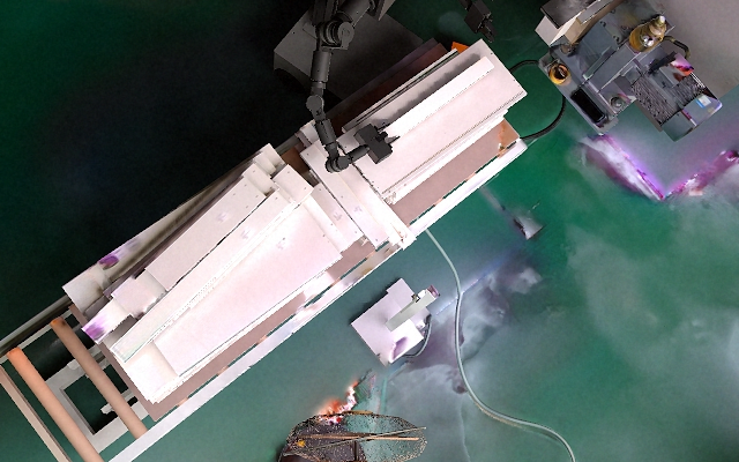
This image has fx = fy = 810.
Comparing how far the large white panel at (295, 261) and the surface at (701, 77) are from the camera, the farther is the surface at (701, 77).
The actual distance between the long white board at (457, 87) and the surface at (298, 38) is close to 1.0m.
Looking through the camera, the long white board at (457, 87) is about 3.6m away.
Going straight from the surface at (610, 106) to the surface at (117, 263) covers 2.4m.
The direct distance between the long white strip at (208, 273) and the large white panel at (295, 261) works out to 0.3m.
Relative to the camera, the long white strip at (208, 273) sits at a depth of 3.1m.
